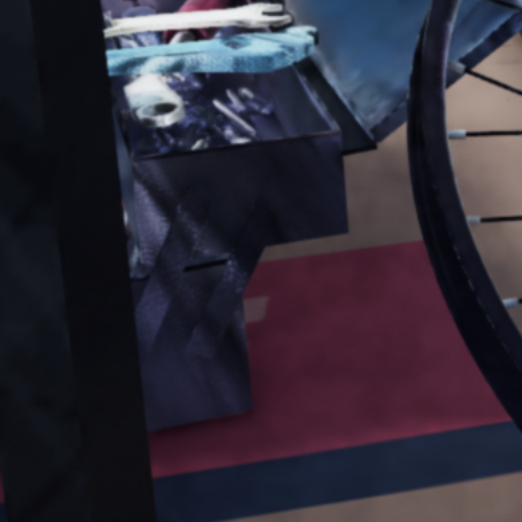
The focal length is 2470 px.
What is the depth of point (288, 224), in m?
1.17
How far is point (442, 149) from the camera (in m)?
0.97
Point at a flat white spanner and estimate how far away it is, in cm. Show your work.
Location: (188, 19)
Edges: (111, 24), (263, 14)
Apparent size = √((263 − 111)² + (24 − 14)²) = 152 px
True size ≈ 7.9 cm
Distance from the camera = focal length × true size / apparent size = 2470 × 7.9 / 152 = 128.4 cm
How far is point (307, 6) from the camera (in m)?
1.33
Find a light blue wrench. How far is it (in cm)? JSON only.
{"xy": [285, 54], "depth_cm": 124.1}
